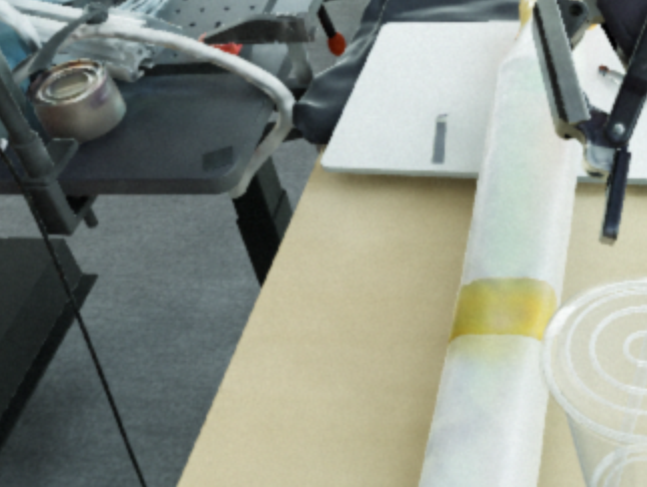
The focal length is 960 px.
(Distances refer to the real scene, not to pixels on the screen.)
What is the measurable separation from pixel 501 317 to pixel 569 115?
166 mm

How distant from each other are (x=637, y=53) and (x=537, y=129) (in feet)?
0.751

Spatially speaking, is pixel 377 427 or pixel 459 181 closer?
pixel 377 427

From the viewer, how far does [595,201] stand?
67.6 cm

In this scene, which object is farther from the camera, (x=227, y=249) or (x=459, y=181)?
(x=227, y=249)

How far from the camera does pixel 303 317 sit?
661 mm

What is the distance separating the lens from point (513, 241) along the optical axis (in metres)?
0.560

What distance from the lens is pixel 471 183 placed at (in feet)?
2.371

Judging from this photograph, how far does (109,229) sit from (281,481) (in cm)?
145.4

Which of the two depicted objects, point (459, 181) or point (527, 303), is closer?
point (527, 303)

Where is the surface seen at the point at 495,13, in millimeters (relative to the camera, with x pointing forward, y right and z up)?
(862, 158, 212)

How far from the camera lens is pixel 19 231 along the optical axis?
2020mm

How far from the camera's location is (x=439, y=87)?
786mm

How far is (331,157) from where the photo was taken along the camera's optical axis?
75.3cm

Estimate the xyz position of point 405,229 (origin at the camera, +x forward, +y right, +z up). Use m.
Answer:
(0.702, 0.061, 0.010)

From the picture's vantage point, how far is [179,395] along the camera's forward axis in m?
1.586

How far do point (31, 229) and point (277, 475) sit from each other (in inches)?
61.46
